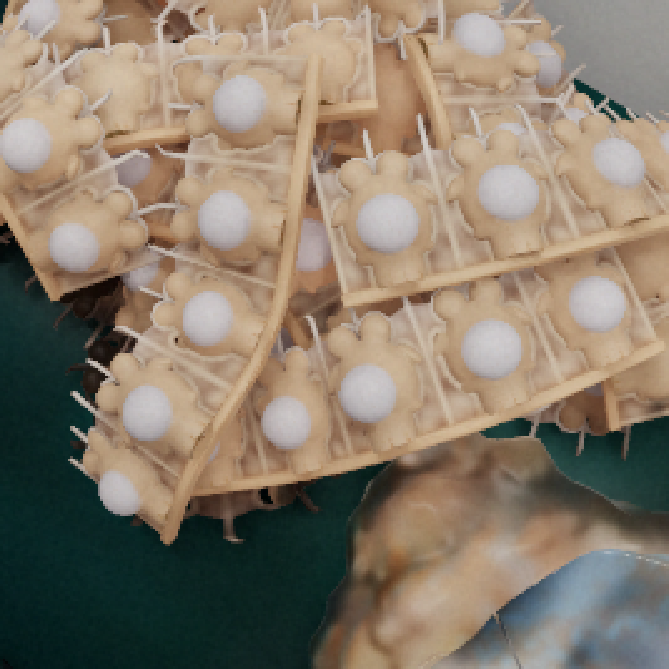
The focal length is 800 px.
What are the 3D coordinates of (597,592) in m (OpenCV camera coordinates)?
(0.062, 0.057, 0.170)

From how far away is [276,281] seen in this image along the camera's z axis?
28.2 cm

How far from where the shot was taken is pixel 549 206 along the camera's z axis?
0.873 feet

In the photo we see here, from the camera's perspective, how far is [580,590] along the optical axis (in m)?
0.171

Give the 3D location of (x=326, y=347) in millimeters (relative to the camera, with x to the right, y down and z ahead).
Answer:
(-3, 4, 287)

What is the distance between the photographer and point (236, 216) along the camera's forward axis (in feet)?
0.871

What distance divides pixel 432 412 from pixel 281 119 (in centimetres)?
11.1

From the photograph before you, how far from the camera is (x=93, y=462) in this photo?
30.8cm

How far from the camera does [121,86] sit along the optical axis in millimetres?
284

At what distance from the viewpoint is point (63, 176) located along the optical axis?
28.2 centimetres

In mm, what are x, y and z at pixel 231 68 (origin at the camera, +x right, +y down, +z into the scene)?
(-35, -97, 277)

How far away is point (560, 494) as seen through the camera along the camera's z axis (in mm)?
298

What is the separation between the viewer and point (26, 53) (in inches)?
11.00

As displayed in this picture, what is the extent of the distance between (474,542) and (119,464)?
5.44 inches
